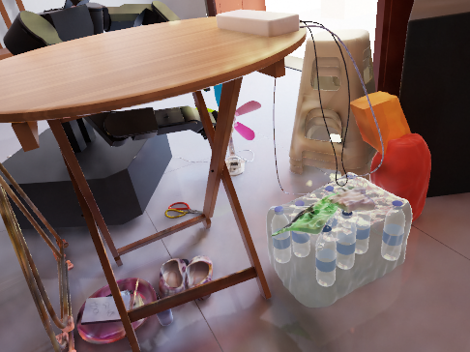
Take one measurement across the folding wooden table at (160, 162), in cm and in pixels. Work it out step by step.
Real size ≈ 73.7 cm
Opposite edges: (105, 32), (214, 291)
Size in pixels = √((214 − 105)² + (291 − 32)²) = 281 px
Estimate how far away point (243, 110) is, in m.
1.578
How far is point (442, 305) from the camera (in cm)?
92.8
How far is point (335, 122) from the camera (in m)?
1.379
